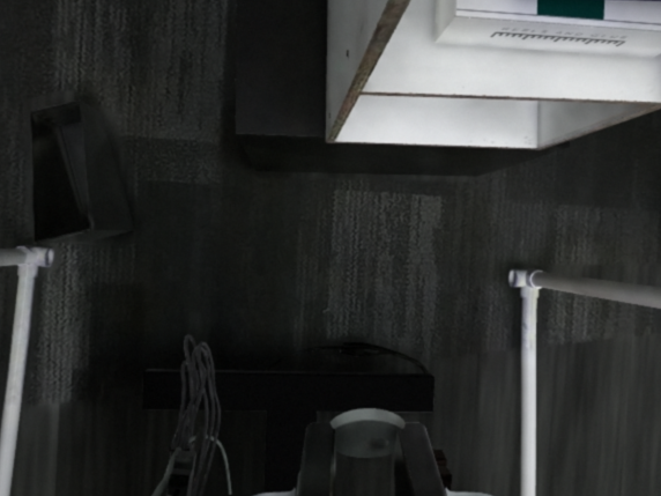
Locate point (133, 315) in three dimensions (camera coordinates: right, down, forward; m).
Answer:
(-0.419, 0.143, 1.339)

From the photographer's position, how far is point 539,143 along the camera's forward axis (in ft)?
2.871

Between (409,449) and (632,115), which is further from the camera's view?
(632,115)

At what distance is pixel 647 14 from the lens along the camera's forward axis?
51.0 centimetres

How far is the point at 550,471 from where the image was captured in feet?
4.647

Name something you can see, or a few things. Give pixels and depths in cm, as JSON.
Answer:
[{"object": "white box", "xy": [512, 16], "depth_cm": 50.1}, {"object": "black open-top container", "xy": [74, 167], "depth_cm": 132.0}]

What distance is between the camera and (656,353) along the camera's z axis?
1.429 m

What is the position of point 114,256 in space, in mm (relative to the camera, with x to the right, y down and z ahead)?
(-456, 17, 1334)

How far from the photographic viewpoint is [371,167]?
1.227m

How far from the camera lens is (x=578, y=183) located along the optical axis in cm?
140.6

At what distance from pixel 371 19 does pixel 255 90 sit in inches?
18.71

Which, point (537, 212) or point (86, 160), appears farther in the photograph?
point (537, 212)

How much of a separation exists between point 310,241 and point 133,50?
546 mm

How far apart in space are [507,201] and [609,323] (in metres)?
0.366

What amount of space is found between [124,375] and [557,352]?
3.145ft

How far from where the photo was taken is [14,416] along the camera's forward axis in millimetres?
1295

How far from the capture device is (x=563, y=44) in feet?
1.832

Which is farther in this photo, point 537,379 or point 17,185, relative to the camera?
point 537,379
